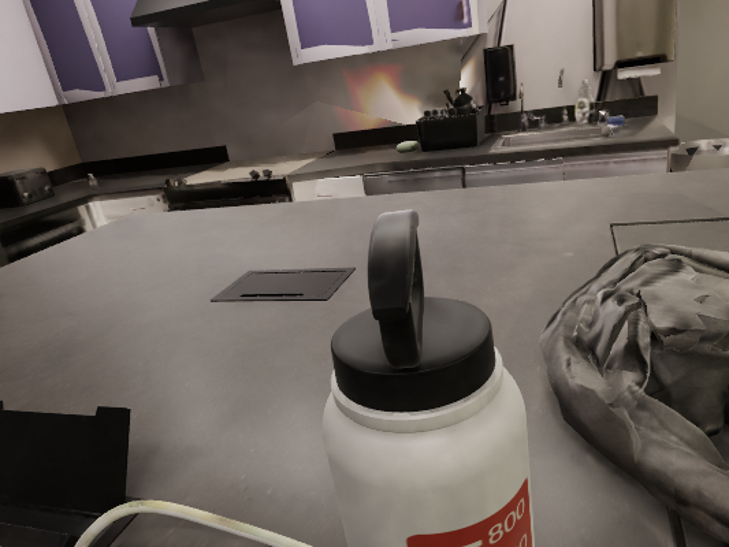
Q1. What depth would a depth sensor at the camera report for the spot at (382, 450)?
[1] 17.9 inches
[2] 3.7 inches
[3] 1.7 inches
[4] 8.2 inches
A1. [4] 8.2 inches

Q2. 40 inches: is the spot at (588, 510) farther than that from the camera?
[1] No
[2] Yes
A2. [1] No

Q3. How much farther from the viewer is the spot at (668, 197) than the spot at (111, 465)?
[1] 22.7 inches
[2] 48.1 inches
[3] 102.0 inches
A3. [1] 22.7 inches

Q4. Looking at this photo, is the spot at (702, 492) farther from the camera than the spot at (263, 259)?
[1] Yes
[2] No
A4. [2] No

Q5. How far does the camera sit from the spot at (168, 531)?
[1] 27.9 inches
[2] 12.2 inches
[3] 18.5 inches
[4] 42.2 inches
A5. [3] 18.5 inches

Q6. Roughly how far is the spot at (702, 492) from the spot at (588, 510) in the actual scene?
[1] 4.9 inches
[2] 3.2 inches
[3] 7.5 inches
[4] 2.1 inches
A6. [2] 3.2 inches

